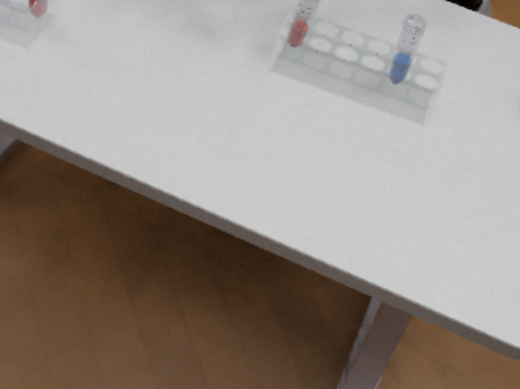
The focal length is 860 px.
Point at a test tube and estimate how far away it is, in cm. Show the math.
Pixel: (408, 24)
Opposite edges: (400, 61), (418, 14)
Span in pixels = √((418 − 400)² + (61 − 14)²) = 50 px
Actual span ≈ 6.6 cm
Distance from the camera = focal length × actual span / span in pixels = 860 × 6.6 / 50 = 113.5 cm
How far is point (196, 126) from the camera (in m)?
1.07
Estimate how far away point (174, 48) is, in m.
1.17
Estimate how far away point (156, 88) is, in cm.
110.9
